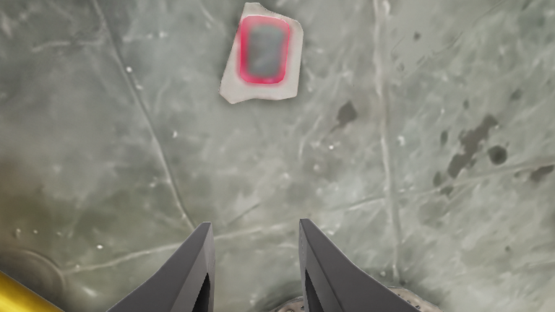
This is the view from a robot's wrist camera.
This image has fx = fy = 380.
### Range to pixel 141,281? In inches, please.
9.2in

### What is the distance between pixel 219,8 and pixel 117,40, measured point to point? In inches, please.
1.8in

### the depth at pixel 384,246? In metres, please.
0.235m

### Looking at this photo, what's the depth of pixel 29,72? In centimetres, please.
16.5cm

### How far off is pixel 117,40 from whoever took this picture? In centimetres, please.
16.1cm

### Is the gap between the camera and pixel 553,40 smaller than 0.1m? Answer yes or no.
No

